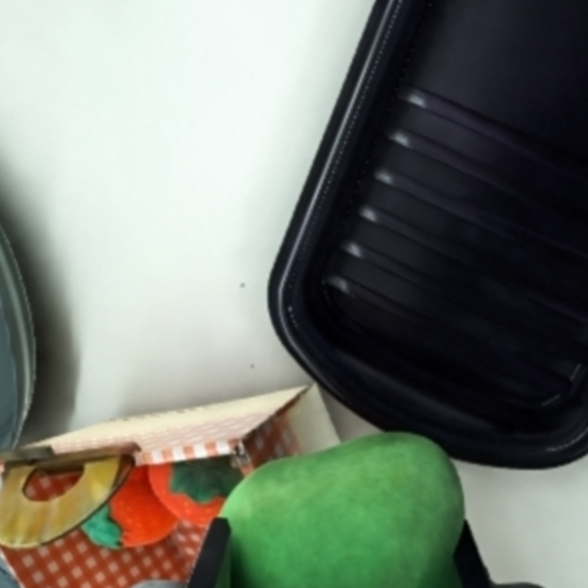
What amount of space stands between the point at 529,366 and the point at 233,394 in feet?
0.480

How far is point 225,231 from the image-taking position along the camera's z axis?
28.8 cm

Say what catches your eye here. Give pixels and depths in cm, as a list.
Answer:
- green plush pear (362, 512): 12.3 cm
- black baking tray (415, 294): 26.2 cm

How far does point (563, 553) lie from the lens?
28.1 cm

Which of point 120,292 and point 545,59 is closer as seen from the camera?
point 545,59

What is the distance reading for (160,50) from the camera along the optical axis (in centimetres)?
27.1

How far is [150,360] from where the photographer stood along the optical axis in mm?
330

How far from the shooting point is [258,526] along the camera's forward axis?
0.132 meters

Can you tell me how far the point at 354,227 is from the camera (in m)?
0.262

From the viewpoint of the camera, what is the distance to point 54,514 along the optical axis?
0.211 meters

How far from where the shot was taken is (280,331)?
0.260m

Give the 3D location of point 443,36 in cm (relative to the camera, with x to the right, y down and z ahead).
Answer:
(5.9, -10.0, 22.3)

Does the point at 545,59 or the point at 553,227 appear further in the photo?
the point at 553,227

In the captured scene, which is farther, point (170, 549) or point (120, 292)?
point (170, 549)

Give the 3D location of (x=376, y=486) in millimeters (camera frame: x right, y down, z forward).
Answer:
(16, 41, 126)

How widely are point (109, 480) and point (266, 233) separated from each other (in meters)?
0.130

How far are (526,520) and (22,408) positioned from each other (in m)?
0.276

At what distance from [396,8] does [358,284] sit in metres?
0.118
